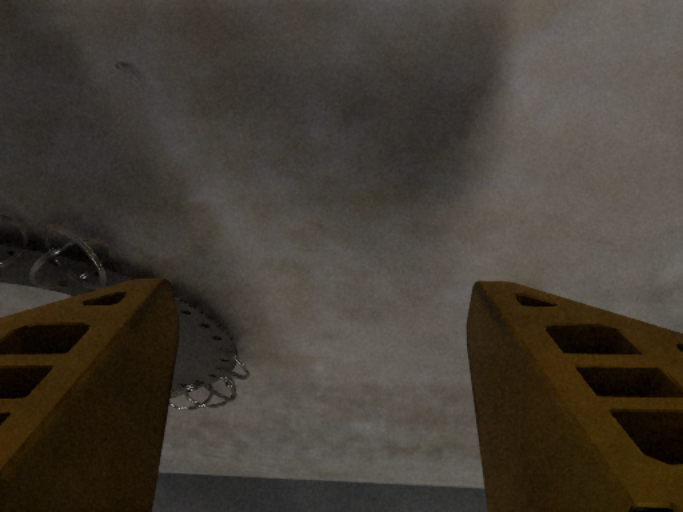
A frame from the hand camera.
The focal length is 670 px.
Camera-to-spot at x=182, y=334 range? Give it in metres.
~0.240 metres
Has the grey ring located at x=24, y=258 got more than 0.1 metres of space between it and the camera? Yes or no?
yes
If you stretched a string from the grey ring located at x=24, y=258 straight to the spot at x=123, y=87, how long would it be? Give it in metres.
~0.086 metres
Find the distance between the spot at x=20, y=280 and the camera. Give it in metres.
~0.211 metres
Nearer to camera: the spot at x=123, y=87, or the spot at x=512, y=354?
the spot at x=512, y=354
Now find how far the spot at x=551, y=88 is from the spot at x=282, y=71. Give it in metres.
~0.051 metres
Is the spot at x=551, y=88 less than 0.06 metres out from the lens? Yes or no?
no
